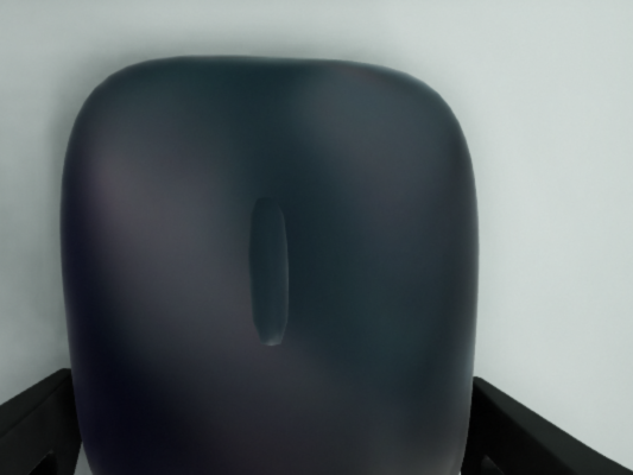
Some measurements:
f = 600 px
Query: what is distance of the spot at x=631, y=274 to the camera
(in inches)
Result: 4.7 inches.
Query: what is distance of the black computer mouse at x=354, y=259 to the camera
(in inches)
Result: 3.2 inches.
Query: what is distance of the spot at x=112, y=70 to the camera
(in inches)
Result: 3.9 inches.
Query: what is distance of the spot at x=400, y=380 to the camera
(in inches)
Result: 3.4 inches.
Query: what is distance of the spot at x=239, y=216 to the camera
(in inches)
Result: 3.1 inches.
